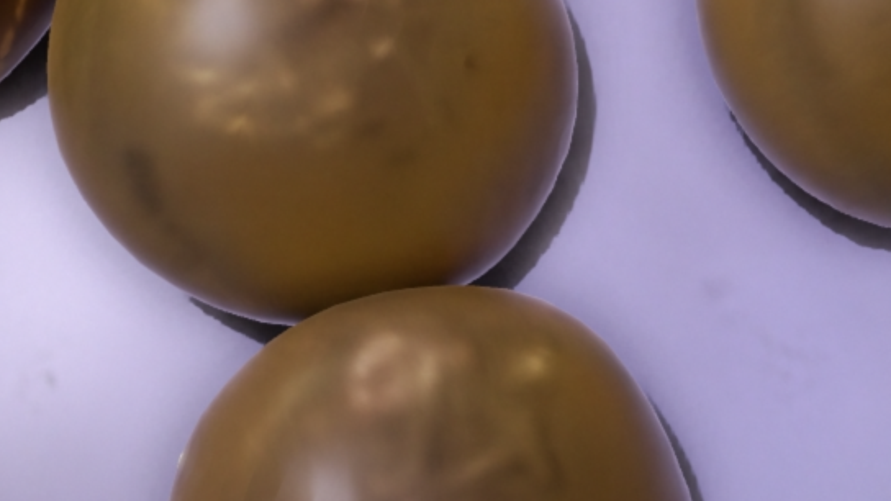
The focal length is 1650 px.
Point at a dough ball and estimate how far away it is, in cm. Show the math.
Position in the image: (421, 85)
Opposite edges: (47, 63), (576, 63)
Size in the image = 576 - 47 = 529 px
Actual size: about 6.3 cm
Distance from the camera = focal length * actual size / size in the image = 1650 * 6.3 / 529 = 19.7 cm
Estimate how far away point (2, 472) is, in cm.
20.3
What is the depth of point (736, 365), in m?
0.215
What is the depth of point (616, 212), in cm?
21.8
